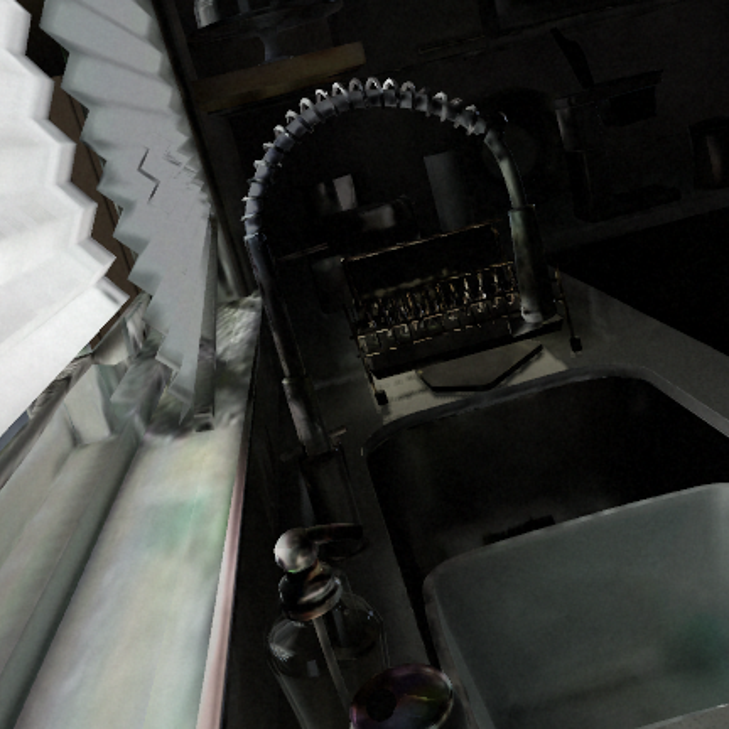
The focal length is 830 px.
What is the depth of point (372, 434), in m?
1.151
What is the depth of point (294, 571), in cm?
50.3
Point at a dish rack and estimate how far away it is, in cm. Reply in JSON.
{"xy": [451, 340], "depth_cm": 135.5}
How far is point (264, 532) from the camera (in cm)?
83.3
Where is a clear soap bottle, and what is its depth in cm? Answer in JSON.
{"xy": [321, 652], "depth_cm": 49.6}
